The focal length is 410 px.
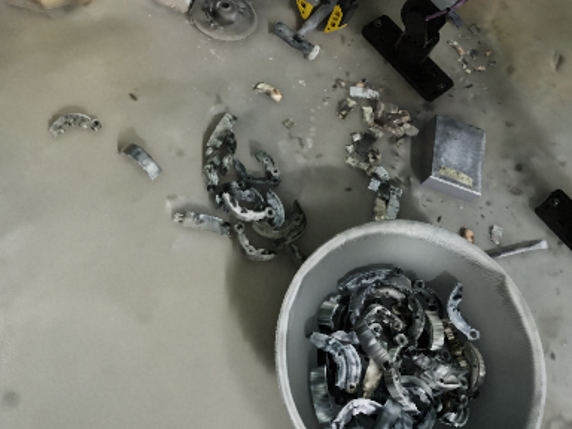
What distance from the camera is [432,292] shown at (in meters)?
0.621

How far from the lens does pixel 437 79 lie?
31.82 inches

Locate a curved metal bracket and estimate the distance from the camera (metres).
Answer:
(243,240), 0.622 metres

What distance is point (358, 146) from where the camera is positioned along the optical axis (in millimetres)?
730

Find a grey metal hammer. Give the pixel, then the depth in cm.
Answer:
(285, 35), 76.6 cm

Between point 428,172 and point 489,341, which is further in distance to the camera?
point 428,172

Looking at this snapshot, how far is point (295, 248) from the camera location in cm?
63.5

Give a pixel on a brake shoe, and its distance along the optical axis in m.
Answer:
(477, 382), 0.586 m

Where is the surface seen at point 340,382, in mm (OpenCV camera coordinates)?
(71, 222, 553)

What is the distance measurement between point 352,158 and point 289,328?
0.328 meters

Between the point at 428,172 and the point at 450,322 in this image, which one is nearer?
the point at 450,322

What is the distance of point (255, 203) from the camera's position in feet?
2.121

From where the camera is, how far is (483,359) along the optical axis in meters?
0.613

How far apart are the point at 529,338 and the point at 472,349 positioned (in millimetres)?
71

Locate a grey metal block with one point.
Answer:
(453, 139)

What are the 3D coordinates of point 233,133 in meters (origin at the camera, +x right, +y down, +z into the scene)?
(-0.087, -0.133, 0.674)

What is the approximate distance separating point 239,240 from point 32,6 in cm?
55.6

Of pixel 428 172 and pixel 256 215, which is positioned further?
pixel 428 172

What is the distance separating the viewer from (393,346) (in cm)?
60.5

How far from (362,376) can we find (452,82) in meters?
0.567

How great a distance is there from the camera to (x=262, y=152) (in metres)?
0.673
